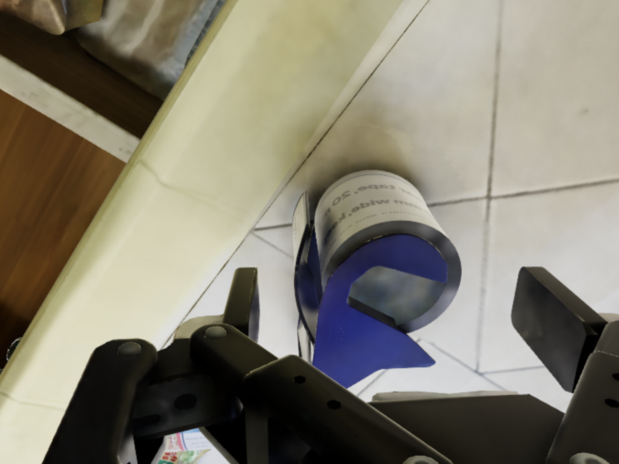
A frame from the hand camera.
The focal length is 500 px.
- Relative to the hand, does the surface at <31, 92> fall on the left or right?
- Left
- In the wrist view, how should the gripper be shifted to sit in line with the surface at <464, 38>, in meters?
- Right: 0.034 m / up: 0.077 m
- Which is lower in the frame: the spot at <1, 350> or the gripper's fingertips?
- The spot at <1, 350>
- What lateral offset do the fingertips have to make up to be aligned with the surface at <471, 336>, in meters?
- Right: 0.063 m
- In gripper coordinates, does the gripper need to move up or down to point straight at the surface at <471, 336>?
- Down
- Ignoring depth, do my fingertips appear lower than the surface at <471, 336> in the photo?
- No
